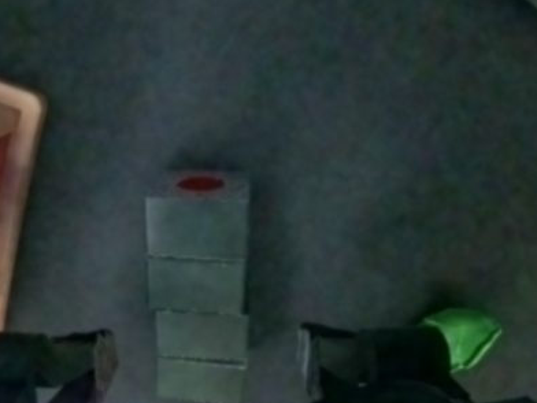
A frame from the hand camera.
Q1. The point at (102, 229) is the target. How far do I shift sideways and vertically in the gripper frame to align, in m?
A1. 0.049 m to the left, 0.039 m up.

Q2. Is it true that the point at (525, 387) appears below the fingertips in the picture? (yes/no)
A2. Yes.

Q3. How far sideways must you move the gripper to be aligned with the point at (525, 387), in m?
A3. 0.175 m to the right.

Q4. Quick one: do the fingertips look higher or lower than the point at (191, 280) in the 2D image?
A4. Lower.

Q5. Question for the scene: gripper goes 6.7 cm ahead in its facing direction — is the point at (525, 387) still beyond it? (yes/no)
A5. No.

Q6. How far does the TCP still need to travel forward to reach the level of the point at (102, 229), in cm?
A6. Approx. 4.1 cm.

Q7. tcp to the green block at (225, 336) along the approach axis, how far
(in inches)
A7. Approx. 0.3 in.

